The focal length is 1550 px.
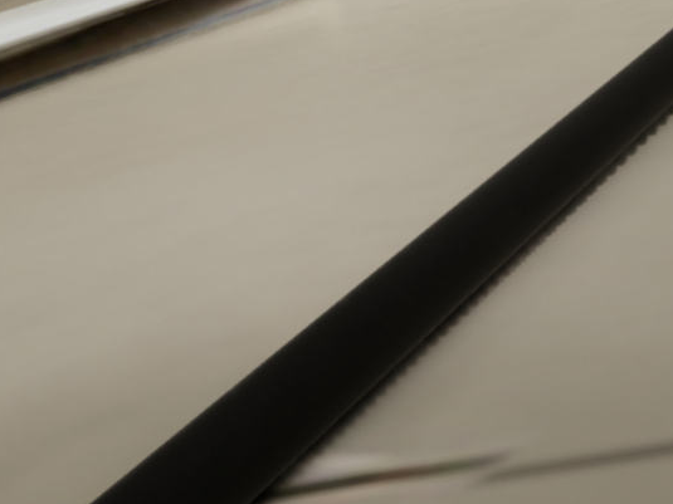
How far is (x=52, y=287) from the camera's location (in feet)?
0.928

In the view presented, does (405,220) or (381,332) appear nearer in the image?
(381,332)

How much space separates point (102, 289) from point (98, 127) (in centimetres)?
20.1

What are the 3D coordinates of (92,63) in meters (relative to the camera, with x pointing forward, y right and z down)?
(0.628, -0.098, -0.076)

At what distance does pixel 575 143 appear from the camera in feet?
0.772

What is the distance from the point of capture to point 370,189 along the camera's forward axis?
282 mm

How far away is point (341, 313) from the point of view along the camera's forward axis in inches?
7.17

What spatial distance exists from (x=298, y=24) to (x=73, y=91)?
0.285ft

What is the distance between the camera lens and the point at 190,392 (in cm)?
20.2

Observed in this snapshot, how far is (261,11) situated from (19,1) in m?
0.749

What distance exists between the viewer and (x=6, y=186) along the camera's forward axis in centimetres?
40.8

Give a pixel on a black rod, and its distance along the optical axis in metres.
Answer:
(294,412), 0.166 metres

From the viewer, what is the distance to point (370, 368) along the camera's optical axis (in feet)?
0.587

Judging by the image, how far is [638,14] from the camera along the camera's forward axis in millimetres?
375

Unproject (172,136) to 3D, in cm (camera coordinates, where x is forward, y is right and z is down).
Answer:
(40.7, -4.3, -3.0)

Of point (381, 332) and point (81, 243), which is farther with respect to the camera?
point (81, 243)

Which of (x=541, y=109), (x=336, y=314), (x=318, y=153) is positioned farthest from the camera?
(x=318, y=153)
